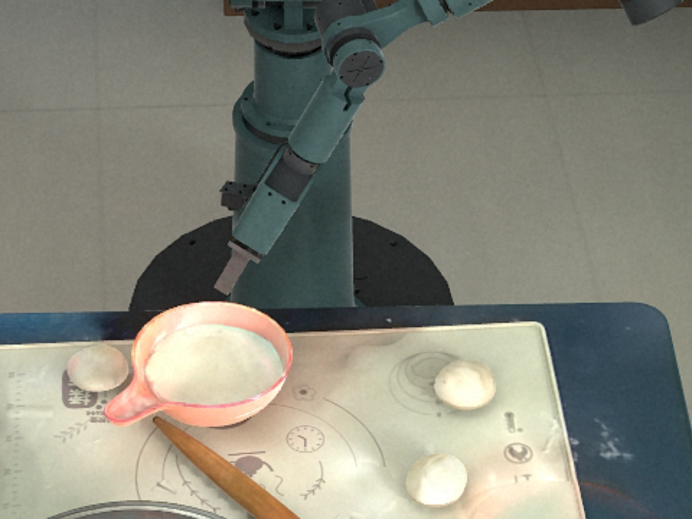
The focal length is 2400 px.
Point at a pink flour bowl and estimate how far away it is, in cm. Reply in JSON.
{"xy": [219, 376], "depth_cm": 256.4}
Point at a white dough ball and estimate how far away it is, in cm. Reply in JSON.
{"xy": [85, 369], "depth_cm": 258.5}
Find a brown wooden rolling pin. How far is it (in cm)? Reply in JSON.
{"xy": [209, 464], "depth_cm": 248.5}
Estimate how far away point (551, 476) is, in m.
2.51
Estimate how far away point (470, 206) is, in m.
4.06
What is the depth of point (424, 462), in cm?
248.0
